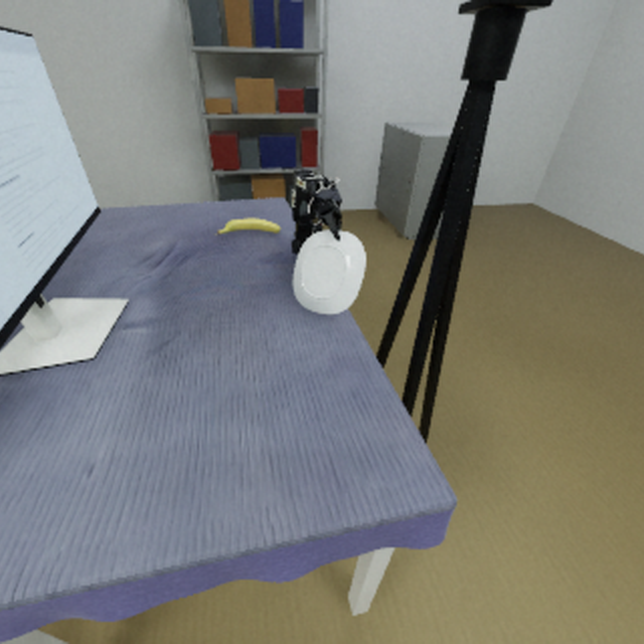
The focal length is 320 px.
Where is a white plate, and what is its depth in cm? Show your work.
Location: (333, 272)
Endpoints: (324, 313), (333, 235)
Size in the image = sqrt((333 - 324)^2 + (313 - 235)^2) = 79 px
Real size: about 18.3 cm
Distance from the camera = focal length * real size / size in the image = 320 * 18.3 / 79 = 74.1 cm
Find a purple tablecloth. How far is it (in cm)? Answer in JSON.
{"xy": [25, 620], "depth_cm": 39.6}
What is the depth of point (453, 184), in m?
0.583
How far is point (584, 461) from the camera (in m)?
1.279
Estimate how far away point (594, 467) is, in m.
1.259
